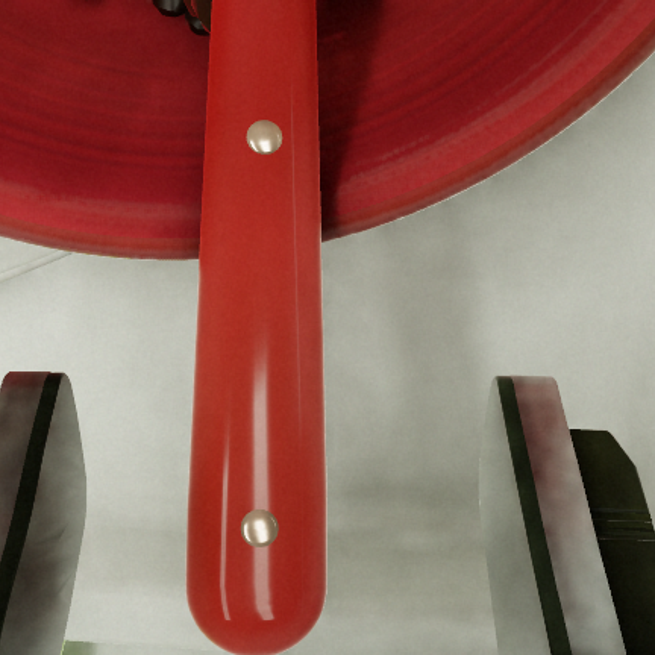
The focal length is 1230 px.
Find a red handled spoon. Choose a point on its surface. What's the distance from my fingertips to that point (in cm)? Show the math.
Where the fingertips would meet: at (282, 422), depth ~ 14.1 cm
Red handled spoon: at (266, 188), depth ~ 15.6 cm
Ahead = object depth - fingertip depth = 15.6 - 14.1 = 1.5 cm
Right of the fingertips ~ -0.2 cm
Down from the fingertips ~ -2.9 cm
Total distance = sqrt(ahead**2 + right**2 + down**2) = sqrt(1.5**2 + (-0.2)**2 + (-2.9)**2) = 3.3 cm
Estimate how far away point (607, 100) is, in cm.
22.1
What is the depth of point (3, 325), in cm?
23.3
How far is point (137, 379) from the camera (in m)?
0.24
